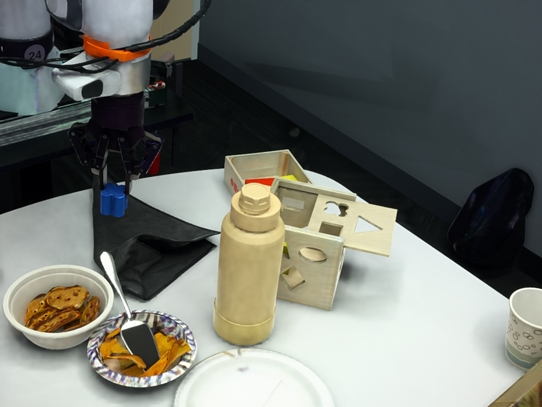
Seen from the camera, the metal serving utensil @ column 137, row 341 lies at a depth of 3.7 ft.
The distance between the lens and the blue clover block @ column 114, row 196 is 3.8 ft.
The chip @ column 137, row 362 sits 3.5 ft from the camera.
Along the optical axis, the surface at column 529, row 65 is offset behind the white bowl @ column 92, row 280 by 3.8 ft.
The camera's distance to the wooden toy box @ column 324, row 270 comes out to 4.0 ft.
The tan water bottle @ column 238, row 325 has a depth from the camera of 3.7 ft.
From the look of it, the surface at column 244, row 173 is 5.0 ft from the camera.
The 3D distance between the chip @ column 137, row 362 and the white bowl @ column 92, row 280 comes to 0.6 ft.
